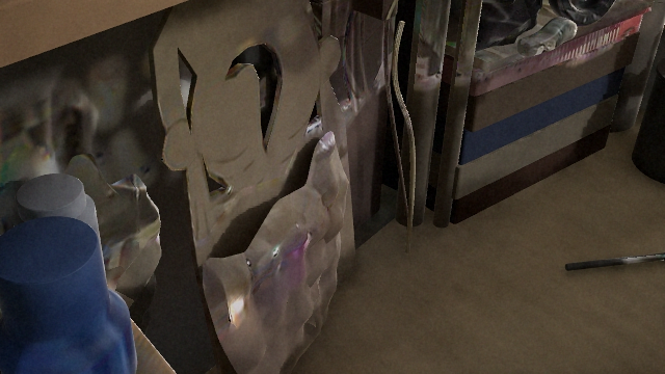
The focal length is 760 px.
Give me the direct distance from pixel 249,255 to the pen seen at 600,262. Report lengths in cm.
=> 33.4 cm.
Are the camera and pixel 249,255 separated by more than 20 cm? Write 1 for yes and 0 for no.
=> 1
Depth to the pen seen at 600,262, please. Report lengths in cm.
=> 64.4 cm.
